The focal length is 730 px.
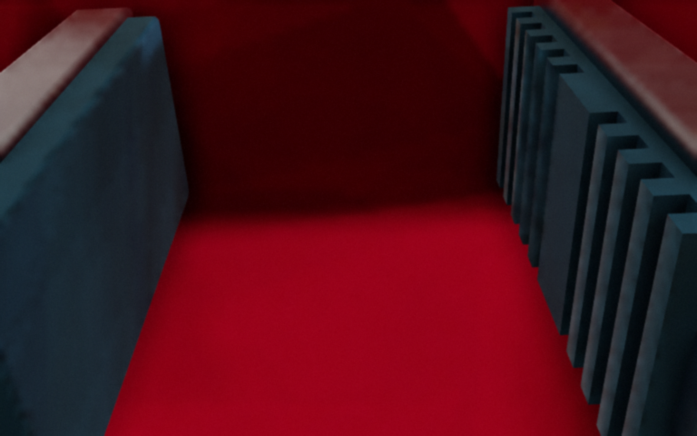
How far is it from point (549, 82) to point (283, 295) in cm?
4.1

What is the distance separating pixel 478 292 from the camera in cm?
8.7

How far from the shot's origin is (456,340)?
0.284ft

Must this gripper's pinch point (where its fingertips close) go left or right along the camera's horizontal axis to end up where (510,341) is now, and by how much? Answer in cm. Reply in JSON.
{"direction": "right", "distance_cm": 2.0}

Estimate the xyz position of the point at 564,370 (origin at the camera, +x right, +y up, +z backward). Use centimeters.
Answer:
(2.5, -1.8, -8.6)

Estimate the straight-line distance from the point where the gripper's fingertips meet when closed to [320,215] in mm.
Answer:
14

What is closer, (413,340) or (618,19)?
(618,19)

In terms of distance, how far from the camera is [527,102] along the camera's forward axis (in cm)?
7.0

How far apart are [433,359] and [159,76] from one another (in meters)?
0.04

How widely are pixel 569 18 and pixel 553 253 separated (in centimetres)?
2.2

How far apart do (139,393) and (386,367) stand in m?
0.03

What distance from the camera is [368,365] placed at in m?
0.09

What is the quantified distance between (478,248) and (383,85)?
2.3 centimetres

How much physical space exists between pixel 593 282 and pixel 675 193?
0.56 inches

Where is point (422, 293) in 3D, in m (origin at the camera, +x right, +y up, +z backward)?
(0.009, -0.009, -0.087)

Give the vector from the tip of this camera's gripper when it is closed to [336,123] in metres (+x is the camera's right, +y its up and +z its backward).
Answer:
(0.000, -0.001, -0.007)

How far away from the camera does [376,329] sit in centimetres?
8.7

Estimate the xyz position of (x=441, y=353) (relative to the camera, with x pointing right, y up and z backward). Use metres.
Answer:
(0.011, -0.016, -0.086)

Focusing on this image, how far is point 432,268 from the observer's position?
0.09m

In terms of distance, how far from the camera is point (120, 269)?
0.198 feet

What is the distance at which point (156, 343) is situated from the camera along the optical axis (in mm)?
87

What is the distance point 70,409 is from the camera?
0.05m

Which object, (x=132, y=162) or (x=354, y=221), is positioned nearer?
(x=132, y=162)
